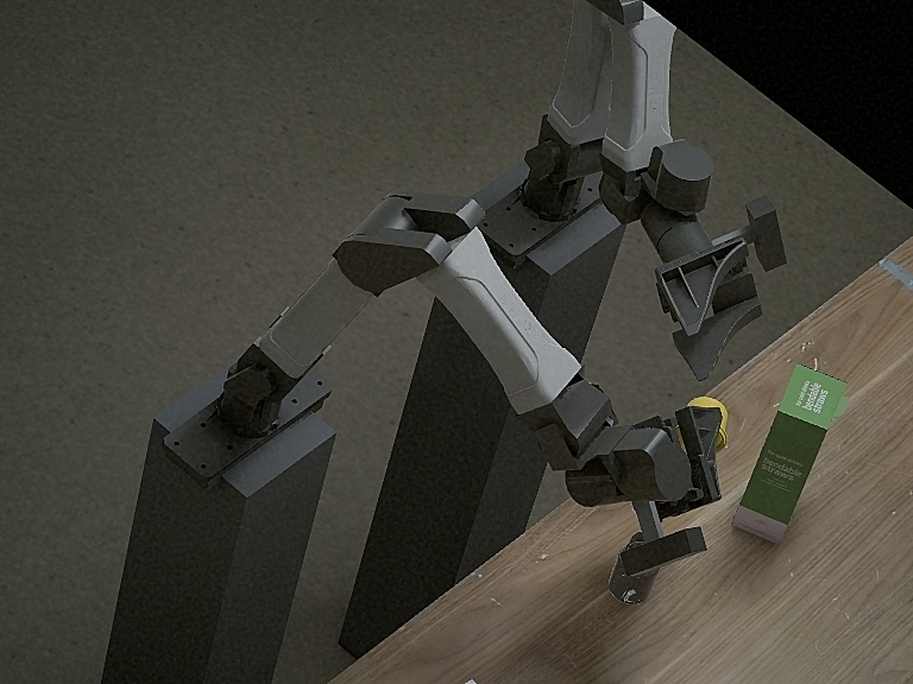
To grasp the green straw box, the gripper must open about 0.2 feet.
